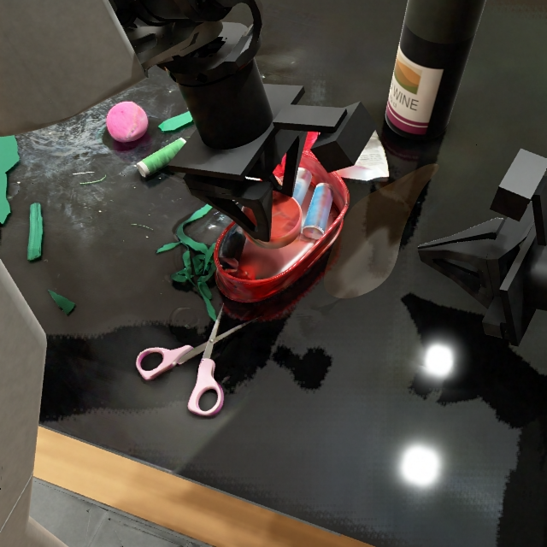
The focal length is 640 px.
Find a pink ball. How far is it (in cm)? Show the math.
Position in the image: (133, 118)
Edges: (111, 136), (141, 106)
Apparent size = √((141 - 111)² + (136 - 106)²) = 42 px
Real size ≈ 4.5 cm
Distance = focal length × real size / apparent size = 640 × 4.5 / 42 = 68.6 cm
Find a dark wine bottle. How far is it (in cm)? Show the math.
Position in the image: (438, 83)
Edges: (395, 59), (464, 72)
Apparent size = √((464 - 395)² + (72 - 59)²) = 70 px
Real size ≈ 6.8 cm
Distance = focal length × real size / apparent size = 640 × 6.8 / 70 = 62.2 cm
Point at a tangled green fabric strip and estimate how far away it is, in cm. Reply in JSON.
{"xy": [196, 258], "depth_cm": 60.6}
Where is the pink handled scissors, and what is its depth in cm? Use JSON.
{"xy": [207, 379], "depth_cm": 53.4}
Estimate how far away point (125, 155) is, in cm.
68.3
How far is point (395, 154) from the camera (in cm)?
68.6
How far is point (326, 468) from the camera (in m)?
0.500
